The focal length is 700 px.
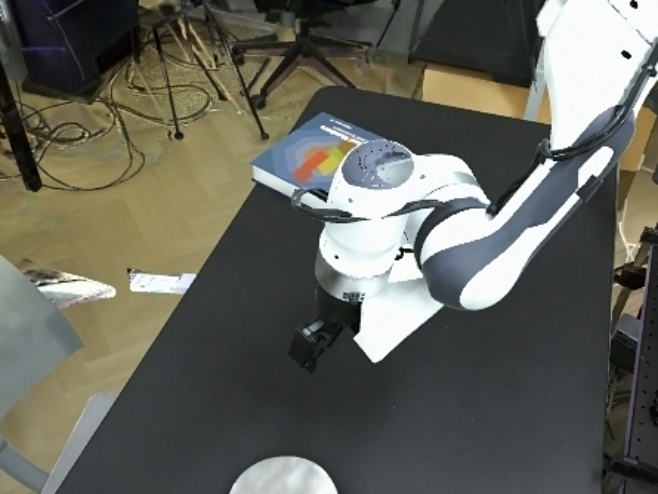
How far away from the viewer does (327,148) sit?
1.428m

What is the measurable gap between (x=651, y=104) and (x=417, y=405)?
2.174 ft

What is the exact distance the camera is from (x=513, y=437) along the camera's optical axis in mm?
983

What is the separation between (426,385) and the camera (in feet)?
3.441

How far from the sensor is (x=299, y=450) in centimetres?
96.4

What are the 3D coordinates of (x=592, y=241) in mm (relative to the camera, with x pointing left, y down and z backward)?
(-491, -9, -1297)

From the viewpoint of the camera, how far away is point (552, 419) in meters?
1.006

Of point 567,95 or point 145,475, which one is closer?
point 567,95

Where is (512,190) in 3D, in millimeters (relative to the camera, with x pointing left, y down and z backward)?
(-183, -56, -700)

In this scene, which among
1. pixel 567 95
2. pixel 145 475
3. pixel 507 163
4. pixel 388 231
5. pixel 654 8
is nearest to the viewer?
pixel 654 8

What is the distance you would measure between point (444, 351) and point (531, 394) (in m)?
0.148

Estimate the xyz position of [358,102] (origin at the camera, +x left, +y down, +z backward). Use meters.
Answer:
(-0.070, -0.331, -1.642)

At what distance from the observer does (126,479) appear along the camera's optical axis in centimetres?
92.9

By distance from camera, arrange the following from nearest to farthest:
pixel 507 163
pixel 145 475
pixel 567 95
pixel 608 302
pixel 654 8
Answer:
pixel 654 8, pixel 567 95, pixel 145 475, pixel 608 302, pixel 507 163

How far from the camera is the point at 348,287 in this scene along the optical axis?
2.565 ft

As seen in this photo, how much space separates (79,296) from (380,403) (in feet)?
2.000

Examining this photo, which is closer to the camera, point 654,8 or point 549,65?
point 654,8

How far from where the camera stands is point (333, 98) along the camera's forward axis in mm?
1654

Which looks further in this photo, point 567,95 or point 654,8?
point 567,95

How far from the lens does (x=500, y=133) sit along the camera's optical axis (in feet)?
5.111

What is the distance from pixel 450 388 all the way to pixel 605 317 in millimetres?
315

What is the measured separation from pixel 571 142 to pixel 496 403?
0.509 m

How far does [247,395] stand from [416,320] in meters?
0.345
